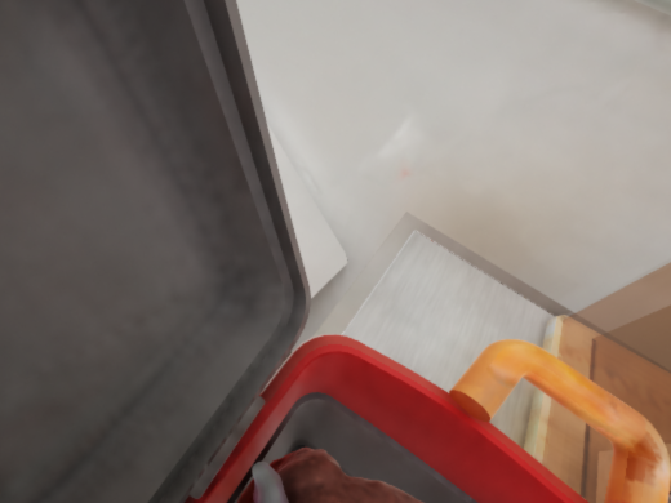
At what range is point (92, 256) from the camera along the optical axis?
6.5 centimetres

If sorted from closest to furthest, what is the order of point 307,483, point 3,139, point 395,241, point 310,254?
point 3,139
point 307,483
point 395,241
point 310,254

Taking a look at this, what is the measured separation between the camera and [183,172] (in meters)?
0.075

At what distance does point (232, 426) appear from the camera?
2.97 inches

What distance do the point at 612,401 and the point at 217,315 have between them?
4.42 inches

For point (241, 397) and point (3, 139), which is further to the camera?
point (241, 397)

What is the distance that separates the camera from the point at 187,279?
0.281 feet

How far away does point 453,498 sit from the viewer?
0.117 m

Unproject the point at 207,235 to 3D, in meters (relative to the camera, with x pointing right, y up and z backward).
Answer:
(-0.034, 0.004, -0.086)

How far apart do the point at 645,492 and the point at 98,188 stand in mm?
145

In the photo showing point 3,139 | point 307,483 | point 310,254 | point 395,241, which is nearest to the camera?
point 3,139

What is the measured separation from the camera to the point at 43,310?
60 millimetres

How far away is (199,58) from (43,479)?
0.087 meters

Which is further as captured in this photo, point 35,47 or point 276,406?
point 276,406

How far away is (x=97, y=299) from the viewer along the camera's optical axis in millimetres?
68

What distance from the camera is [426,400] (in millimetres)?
92

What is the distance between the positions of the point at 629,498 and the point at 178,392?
11.9cm

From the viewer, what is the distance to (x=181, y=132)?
68mm

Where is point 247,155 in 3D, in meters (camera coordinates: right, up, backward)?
(-0.018, 0.019, -0.066)

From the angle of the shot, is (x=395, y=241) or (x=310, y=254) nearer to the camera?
(x=395, y=241)

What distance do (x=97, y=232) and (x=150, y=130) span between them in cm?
2.3

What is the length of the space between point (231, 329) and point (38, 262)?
0.151 ft

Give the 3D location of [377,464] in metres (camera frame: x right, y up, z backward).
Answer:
(0.018, -0.096, -0.137)
